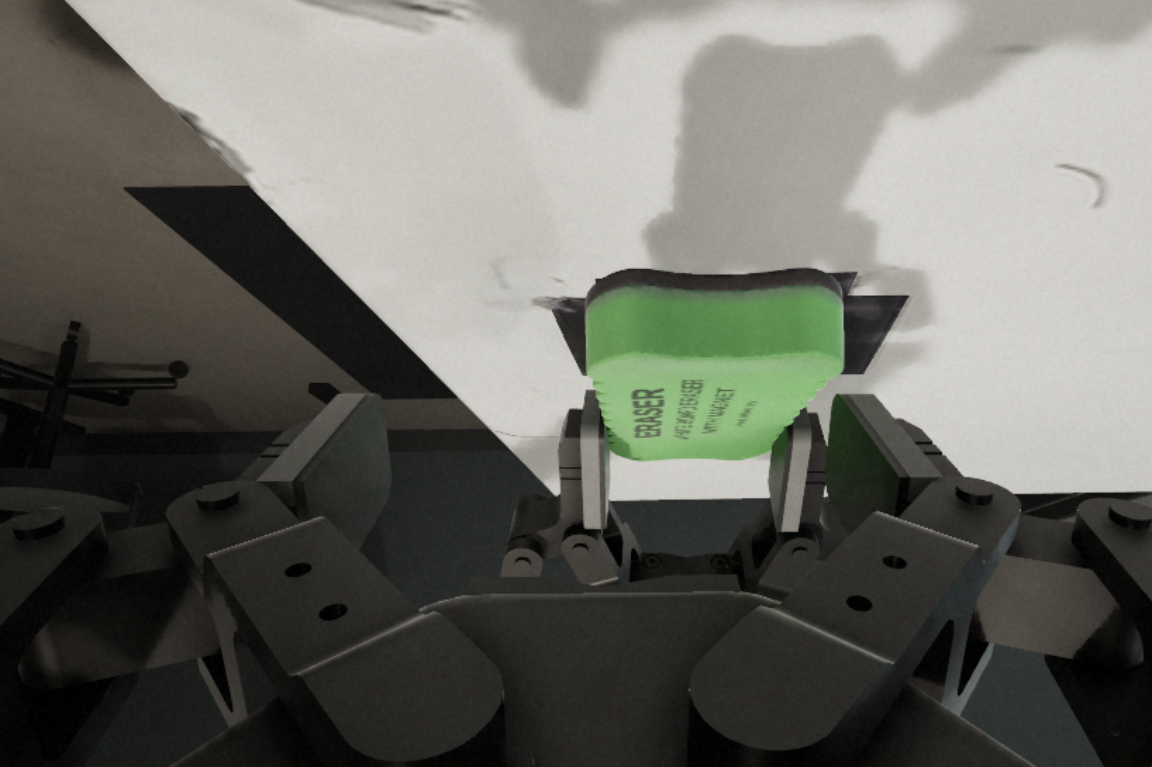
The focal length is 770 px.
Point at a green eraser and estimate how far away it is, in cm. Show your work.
Location: (752, 376)
Opposite edges: (585, 365), (843, 363)
Size in pixels = sqrt((843 - 585)^2 + (365 - 363)^2) = 258 px
Physical size: about 5.0 cm
Distance from the camera = focal length * physical size / size in pixels = 770 * 5.0 / 258 = 14.9 cm
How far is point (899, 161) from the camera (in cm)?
23.5
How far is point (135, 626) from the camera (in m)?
0.10
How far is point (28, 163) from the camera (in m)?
1.50
